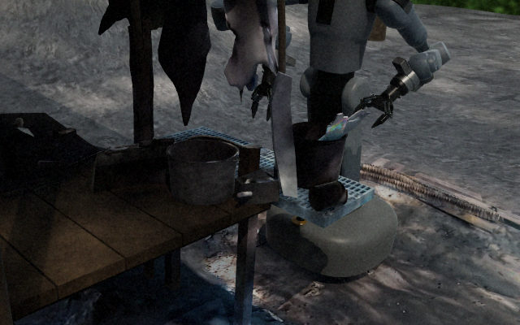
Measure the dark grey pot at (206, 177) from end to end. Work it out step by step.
Actual size ~ 20.1 cm
Edges: (169, 172), (235, 172)
Size in pixels = 235 - 169 = 66 px
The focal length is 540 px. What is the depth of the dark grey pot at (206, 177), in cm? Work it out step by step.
Distance = focal length * actual size / size in pixels = 540 * 20.1 / 66 = 164.5 cm
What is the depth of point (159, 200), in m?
1.653
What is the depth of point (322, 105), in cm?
222.0
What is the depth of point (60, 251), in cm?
136.1
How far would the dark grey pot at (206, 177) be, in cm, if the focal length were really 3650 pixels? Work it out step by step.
Distance = focal length * actual size / size in pixels = 3650 * 20.1 / 66 = 1111.6 cm
